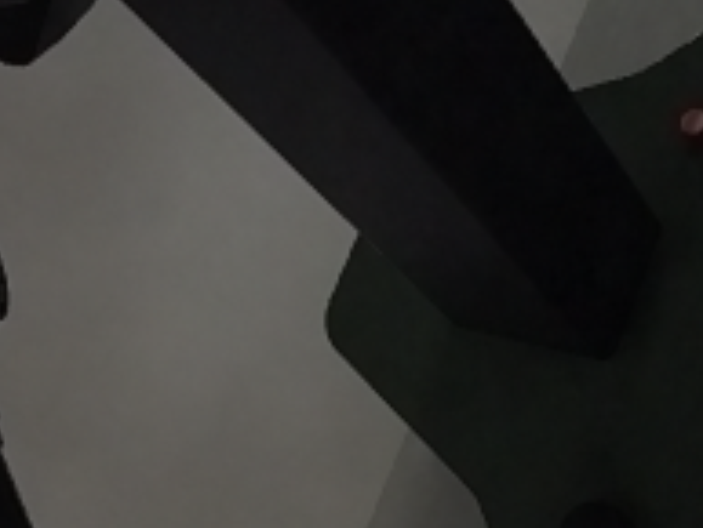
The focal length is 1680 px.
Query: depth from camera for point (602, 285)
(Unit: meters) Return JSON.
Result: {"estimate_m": 1.46}
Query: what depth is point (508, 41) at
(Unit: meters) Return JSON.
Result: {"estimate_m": 1.25}
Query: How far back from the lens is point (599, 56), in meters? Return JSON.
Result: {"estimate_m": 2.05}
